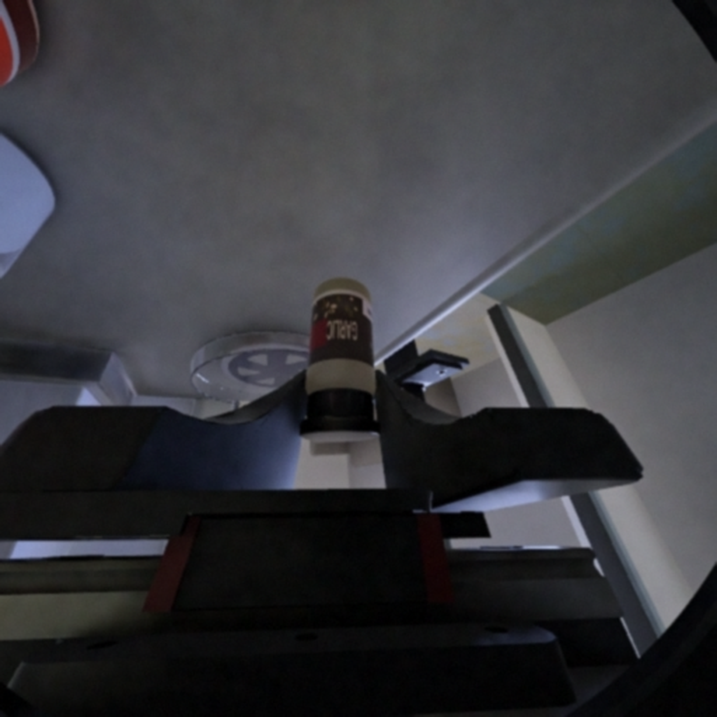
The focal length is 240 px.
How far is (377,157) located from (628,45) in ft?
0.390

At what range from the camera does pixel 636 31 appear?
0.104m

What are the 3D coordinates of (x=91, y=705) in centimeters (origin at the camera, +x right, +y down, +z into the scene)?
(-2.1, 2.8, 1.9)

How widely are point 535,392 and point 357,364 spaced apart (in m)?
1.610

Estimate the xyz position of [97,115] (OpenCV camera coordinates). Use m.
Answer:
(-0.121, -0.112, 0.109)

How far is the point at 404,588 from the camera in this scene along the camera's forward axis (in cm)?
2.5

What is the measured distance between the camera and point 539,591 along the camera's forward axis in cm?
2.9

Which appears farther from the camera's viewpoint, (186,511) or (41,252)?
(41,252)

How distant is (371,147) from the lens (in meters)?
0.131

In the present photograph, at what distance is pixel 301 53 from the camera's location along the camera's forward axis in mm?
100

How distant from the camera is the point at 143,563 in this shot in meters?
0.029

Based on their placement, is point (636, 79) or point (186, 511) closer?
point (186, 511)

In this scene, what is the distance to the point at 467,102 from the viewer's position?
11.9cm

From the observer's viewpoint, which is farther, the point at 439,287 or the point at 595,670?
the point at 439,287

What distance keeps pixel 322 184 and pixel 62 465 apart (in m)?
0.167

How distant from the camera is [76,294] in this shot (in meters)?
0.198
